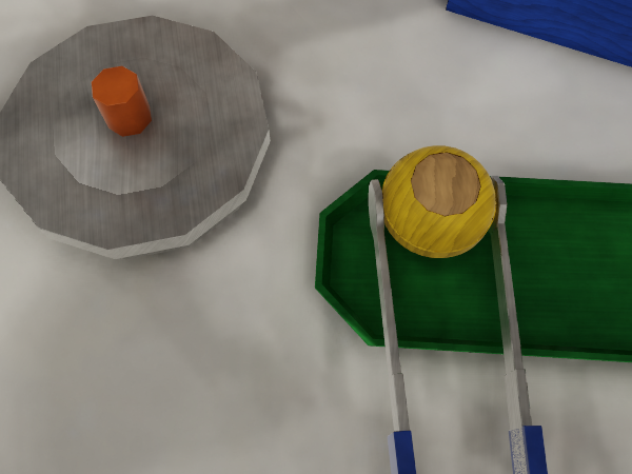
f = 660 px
Can you see whether the yellow rounded toy food at (428, 208) or the surface at (273, 313) is farther from the camera?
surface at (273, 313)
Is it the case that the surface at (364, 6) is closer to the camera than the lid at (96, 170)?
no
Between the surface at (621, 126) and the surface at (83, 357), which is at greater depth?
surface at (621, 126)
Is the surface at (616, 115) in excess of 50 cm from the lens?
no
